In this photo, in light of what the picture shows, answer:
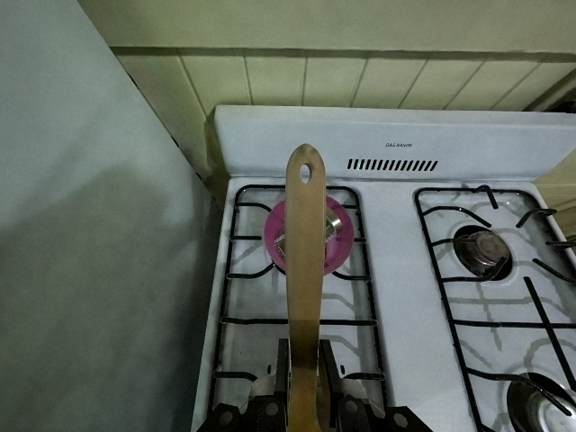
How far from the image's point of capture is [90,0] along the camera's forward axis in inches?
7.69

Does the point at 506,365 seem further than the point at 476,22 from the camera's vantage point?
Yes

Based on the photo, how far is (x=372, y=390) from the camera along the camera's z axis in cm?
27.1

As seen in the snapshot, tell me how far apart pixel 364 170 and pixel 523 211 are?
1.061ft

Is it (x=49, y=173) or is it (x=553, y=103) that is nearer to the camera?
(x=49, y=173)

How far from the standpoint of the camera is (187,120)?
352mm

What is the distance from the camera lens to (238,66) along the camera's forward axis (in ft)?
0.890

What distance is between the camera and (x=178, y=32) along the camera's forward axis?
22.1cm

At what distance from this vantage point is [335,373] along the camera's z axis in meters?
0.104

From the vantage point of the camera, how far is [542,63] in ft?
0.907

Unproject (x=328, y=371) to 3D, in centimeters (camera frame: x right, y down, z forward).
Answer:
(2.2, 8.4, 10.6)

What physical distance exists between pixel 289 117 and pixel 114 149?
0.734ft

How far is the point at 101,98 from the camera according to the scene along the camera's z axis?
17.7 cm

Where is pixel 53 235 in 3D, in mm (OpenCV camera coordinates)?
(-168, 14, 140)

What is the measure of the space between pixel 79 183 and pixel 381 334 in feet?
1.253

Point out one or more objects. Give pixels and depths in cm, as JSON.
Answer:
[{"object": "wooden spatula", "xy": [304, 221], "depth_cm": 11.5}, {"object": "burner grate", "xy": [567, 262], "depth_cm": 32.4}]

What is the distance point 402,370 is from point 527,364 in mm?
201

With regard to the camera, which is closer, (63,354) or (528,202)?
(63,354)
